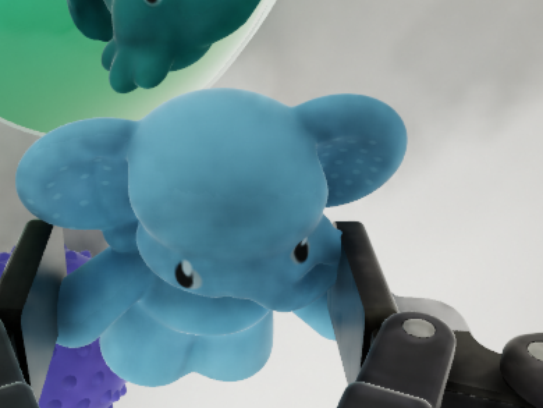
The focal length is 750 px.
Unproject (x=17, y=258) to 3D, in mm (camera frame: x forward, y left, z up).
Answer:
(142, 49, -11)

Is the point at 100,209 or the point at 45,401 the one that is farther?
the point at 45,401

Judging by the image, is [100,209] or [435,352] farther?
[100,209]

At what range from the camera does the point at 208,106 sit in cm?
13.7

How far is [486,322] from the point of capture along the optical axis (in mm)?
284

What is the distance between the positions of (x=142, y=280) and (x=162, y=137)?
42 mm

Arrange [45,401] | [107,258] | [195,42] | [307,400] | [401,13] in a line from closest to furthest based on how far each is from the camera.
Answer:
[107,258] < [195,42] < [401,13] < [45,401] < [307,400]

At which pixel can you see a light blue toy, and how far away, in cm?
[203, 262], 14.2 cm

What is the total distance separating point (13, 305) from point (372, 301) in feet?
0.207

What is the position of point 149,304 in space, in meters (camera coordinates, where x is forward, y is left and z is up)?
(0.167, 0.027, -0.023)

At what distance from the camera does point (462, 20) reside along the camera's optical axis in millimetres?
250

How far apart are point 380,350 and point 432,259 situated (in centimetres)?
17.0

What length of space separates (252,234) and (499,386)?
47 millimetres

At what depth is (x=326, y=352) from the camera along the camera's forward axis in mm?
315

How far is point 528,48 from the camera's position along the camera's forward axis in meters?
0.246

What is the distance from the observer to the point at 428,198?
0.905ft

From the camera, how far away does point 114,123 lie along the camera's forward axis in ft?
0.453

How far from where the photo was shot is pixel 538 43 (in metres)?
0.245
